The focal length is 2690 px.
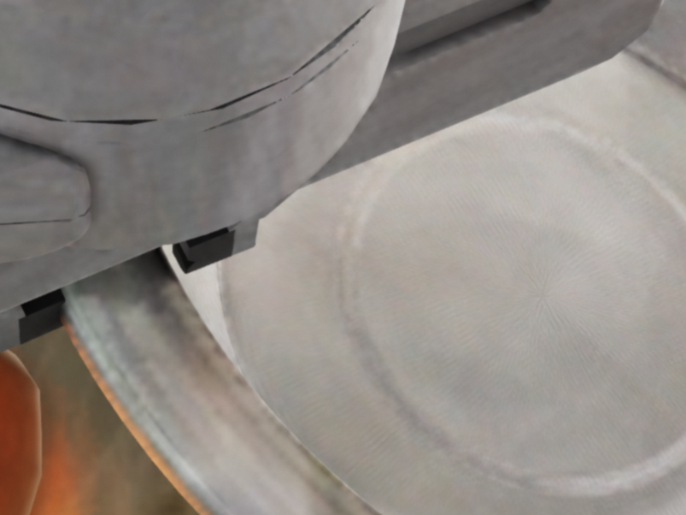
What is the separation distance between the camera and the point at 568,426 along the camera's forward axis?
2.072 ft

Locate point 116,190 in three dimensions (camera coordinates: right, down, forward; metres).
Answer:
(-0.031, -0.009, 0.365)

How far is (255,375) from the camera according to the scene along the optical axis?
614 mm

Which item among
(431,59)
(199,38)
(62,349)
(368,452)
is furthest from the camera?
(62,349)

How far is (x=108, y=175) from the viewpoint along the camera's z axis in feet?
1.182

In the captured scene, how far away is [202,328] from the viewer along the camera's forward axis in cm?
50.1

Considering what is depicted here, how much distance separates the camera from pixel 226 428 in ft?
1.610

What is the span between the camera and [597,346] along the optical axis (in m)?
0.645

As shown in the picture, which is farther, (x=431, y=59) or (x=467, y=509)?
(x=467, y=509)

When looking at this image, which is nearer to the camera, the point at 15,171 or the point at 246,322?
the point at 15,171

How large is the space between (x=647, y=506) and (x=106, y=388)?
7.16 inches

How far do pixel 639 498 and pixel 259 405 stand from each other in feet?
0.526

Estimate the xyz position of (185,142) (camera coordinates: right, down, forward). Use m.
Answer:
(-0.021, -0.015, 0.353)

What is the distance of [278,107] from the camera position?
1.169 ft

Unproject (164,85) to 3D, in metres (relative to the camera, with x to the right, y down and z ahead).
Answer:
(-0.022, -0.022, 0.338)

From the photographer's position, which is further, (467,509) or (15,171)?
(467,509)

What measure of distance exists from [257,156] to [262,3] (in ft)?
0.132

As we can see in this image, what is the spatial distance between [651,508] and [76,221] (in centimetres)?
28.9

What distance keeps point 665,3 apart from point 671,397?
0.355 ft

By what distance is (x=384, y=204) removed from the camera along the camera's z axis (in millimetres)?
646

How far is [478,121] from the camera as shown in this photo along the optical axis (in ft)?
2.186

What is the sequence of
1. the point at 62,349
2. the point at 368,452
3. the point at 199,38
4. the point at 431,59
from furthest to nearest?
the point at 62,349 > the point at 368,452 > the point at 431,59 > the point at 199,38

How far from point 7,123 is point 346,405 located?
278mm
